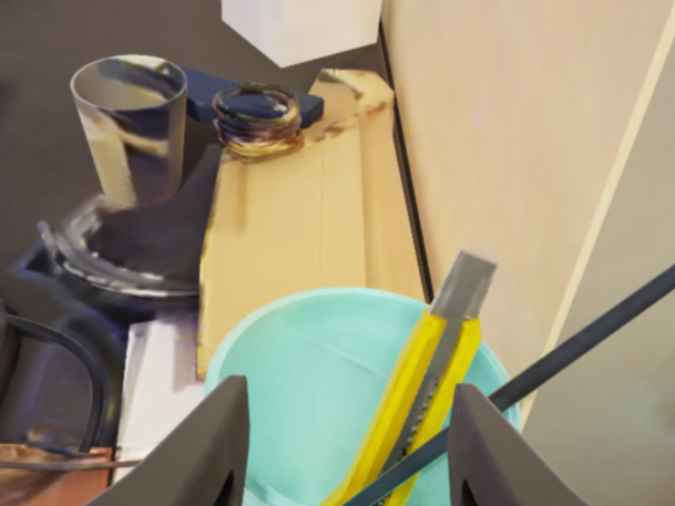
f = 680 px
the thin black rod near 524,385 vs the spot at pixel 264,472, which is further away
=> spot at pixel 264,472
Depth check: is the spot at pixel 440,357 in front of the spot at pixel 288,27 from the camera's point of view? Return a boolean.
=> True
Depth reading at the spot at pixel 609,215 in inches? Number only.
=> 15.8
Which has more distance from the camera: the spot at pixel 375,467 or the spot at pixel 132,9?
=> spot at pixel 132,9
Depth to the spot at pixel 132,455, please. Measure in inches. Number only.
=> 10.6
